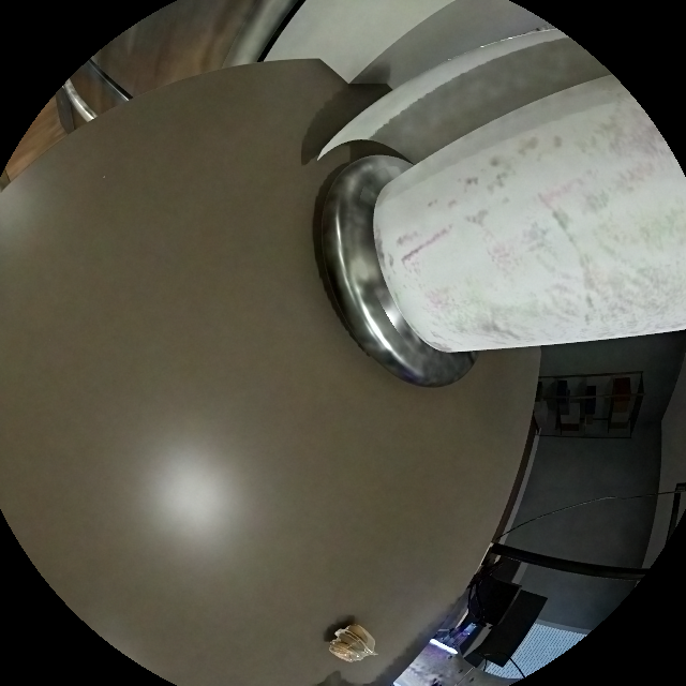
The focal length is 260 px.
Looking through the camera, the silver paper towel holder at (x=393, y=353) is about 141 millimeters away.
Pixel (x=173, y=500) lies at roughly 88 millimeters from the camera.
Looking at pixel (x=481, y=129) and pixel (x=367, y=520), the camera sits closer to pixel (x=481, y=129).
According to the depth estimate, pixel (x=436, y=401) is 203 millimeters from the camera.
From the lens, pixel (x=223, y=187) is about 115 millimeters away.
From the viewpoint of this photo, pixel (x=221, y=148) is 113 millimeters away.
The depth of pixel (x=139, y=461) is 83 millimeters.
